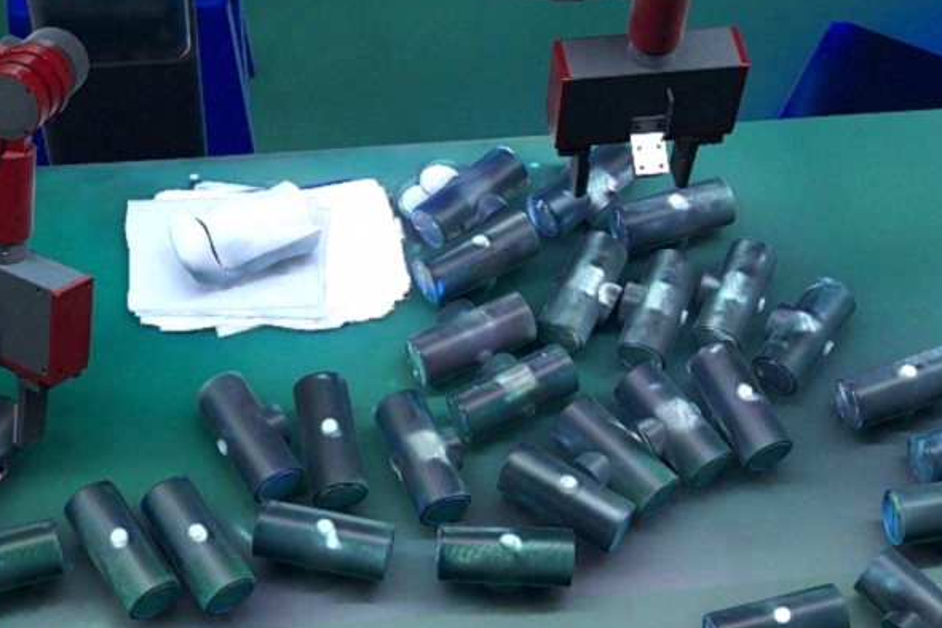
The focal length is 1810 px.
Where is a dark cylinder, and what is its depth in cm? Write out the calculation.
Pixel: (783, 353)
Edge pixels: (772, 311), (826, 354)
Size in pixels = sqrt((826 - 772)^2 + (354 - 311)^2) = 69 px
Real size ≈ 6.1 cm
Distance from the camera = focal length * real size / size in pixels = 1810 * 6.1 / 69 = 160.0 cm
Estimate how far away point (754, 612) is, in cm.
144.2
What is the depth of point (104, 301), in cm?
163.5
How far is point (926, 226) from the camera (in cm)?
174.4
